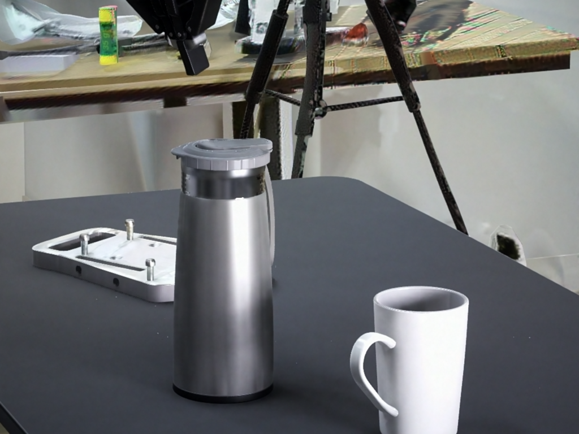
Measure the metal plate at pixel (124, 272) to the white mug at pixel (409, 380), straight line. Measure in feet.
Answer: 1.9 ft
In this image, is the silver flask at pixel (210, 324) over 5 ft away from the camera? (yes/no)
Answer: Yes
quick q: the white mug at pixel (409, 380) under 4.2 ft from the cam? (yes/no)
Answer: No
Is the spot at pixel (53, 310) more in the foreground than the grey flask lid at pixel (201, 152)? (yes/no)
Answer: No
